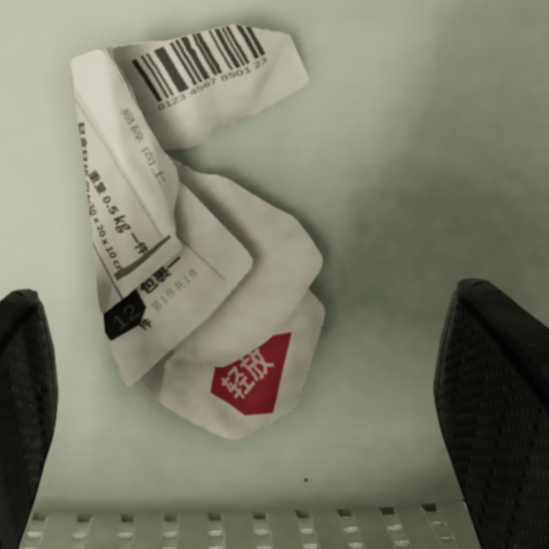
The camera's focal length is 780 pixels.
Q1. Where's the spot at pixel (379, 518) relative to you, gripper frame, all three ways in millimetres? Reply in plain English.
A1. 32 millimeters to the right, 72 millimeters down and 29 millimeters forward, gripper frame.

Q2. Determine the lateral and vertical displacement of the end effector required to align it with the spot at pixel (536, 27) in the gripper's own frame. (Unit: millimetres) Tell me briefly.
A2. Just 60 millimeters to the right and 33 millimeters up.

Q3. Tell me if the tool tip is pointed at the spot at pixel (417, 355) with no more than 20 millimeters of miss.
A3. no

Q4. How far is it, along the gripper's heading, from the fingertips to the spot at pixel (417, 355) in millimetres? Tell me briefly.
A4. Roughly 47 millimeters.

Q5. how far sideways is the white crumpled waste paper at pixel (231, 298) from the tool tip
(Unit: millimetres) Tell me briefly.
A5. Roughly 3 millimeters to the left.

